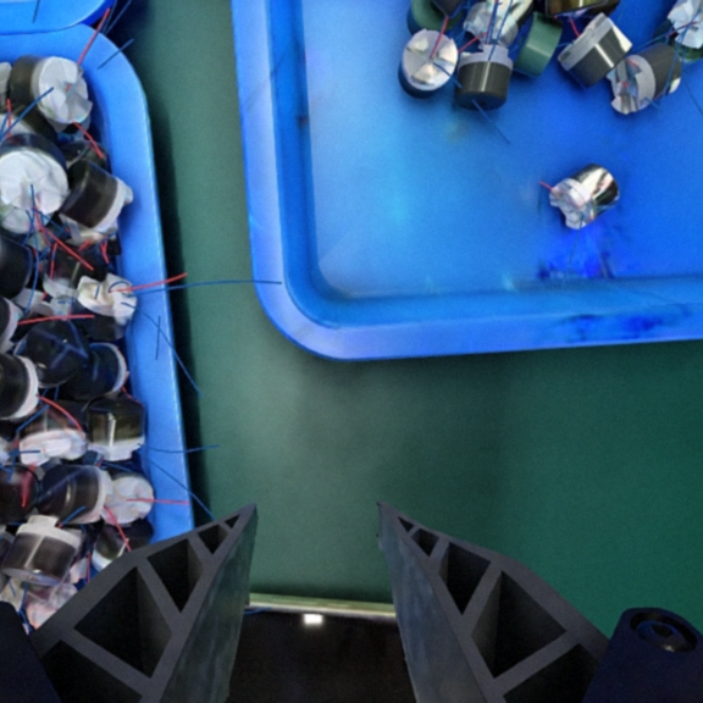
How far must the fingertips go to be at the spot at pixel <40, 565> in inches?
4.0
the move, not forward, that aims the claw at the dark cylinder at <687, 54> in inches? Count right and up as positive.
(5.7, 5.6)
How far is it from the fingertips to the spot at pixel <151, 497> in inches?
4.1
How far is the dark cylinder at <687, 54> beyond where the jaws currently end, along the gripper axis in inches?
4.0
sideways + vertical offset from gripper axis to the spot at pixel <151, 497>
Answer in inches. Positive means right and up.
(-2.5, -1.0)
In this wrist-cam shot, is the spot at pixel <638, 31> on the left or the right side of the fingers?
right
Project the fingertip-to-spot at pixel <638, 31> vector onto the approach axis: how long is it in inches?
4.3
